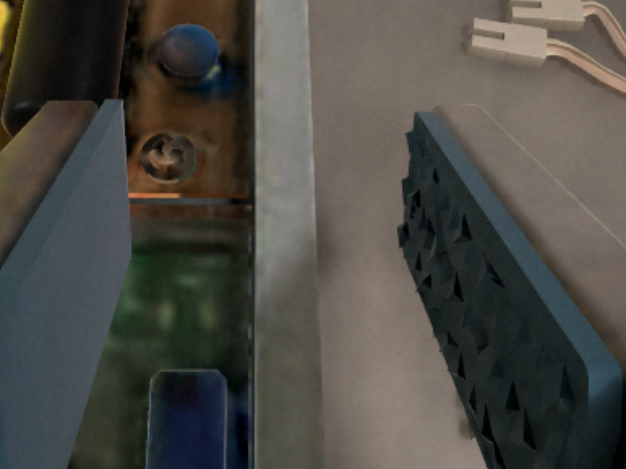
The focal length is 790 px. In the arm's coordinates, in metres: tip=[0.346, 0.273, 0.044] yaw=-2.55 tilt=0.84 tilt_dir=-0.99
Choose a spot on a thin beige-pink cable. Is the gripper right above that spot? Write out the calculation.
Thin beige-pink cable: at (553, 46)
Where the gripper would land: (259, 263)
Error right in the picture: about 0.051 m
Error up in the picture: about 0.040 m
Picture right, in the arm's axes = (cos(yaw), sin(yaw)) = (cos(-2.55), sin(-2.55)) = (-0.830, -0.558)
Picture up, in the arm's axes = (-sin(yaw), cos(yaw)) = (0.558, -0.830)
Move = error right * picture right + error up * picture up = 0.051 * (-0.830, -0.558) + 0.040 * (0.558, -0.830) = (-0.020, -0.062) m
New position = tip + move = (0.346, 0.273) + (-0.020, -0.062) = (0.326, 0.211) m
Length of the move = sqrt((-0.020)^2 + (-0.062)^2) = 0.065 m
Lined up (within 0.02 m)? 0.065 >= 0.02, so no
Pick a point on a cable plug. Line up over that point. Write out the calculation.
Cable plug: at (519, 38)
Where the gripper would land: (259, 263)
Error right in the picture: about 0.045 m
Error up in the picture: about 0.042 m
Picture right, in the arm's axes = (cos(yaw), sin(yaw)) = (cos(-2.55), sin(-2.55)) = (-0.830, -0.558)
Picture up, in the arm's axes = (-sin(yaw), cos(yaw)) = (0.558, -0.830)
Move = error right * picture right + error up * picture up = 0.045 * (-0.830, -0.558) + 0.042 * (0.558, -0.830) = (-0.014, -0.060) m
New position = tip + move = (0.346, 0.273) + (-0.014, -0.060) = (0.332, 0.213) m
Length of the move = sqrt((-0.014)^2 + (-0.060)^2) = 0.062 m
Lined up before the move (within 0.02 m)? 0.062 >= 0.02, so no
